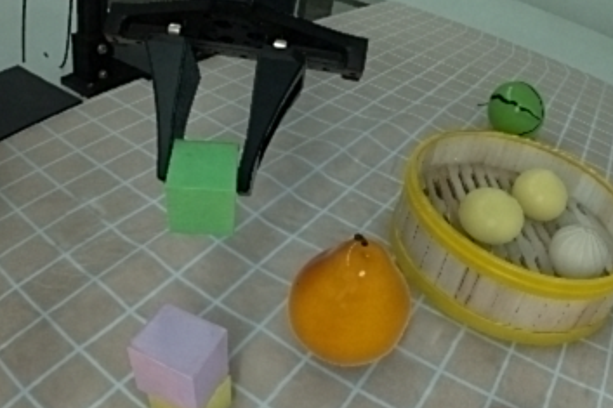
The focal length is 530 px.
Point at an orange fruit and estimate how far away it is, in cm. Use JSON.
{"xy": [369, 296], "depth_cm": 29.3}
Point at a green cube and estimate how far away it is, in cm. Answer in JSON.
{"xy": [214, 164], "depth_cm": 24.4}
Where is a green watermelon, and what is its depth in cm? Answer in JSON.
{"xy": [516, 98], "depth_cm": 62.4}
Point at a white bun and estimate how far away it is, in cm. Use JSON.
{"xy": [580, 256], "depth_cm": 39.5}
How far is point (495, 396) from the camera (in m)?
0.334
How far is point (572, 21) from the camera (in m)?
1.526
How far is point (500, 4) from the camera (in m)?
1.457
